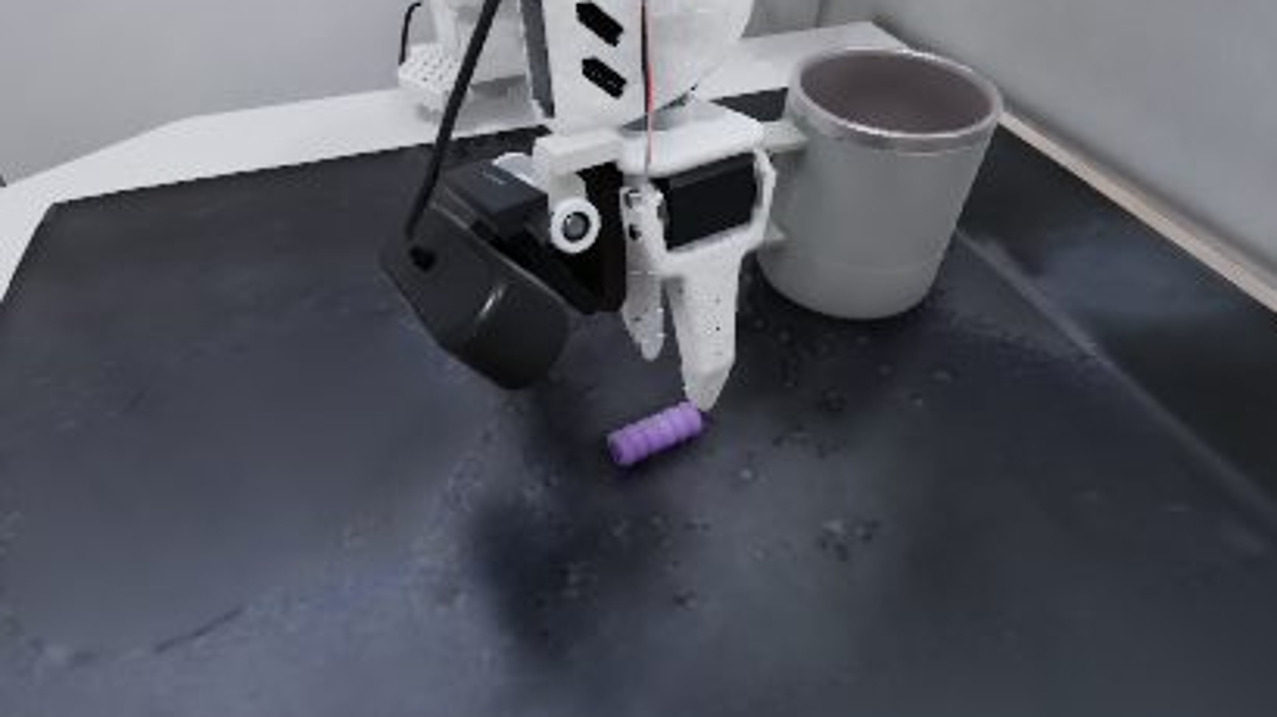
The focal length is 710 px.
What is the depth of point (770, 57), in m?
0.562
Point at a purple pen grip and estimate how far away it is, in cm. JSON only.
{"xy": [671, 422], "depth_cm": 28.3}
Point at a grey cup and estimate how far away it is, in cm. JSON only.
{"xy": [848, 173], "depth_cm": 29.4}
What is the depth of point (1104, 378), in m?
0.316
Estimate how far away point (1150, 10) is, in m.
0.388
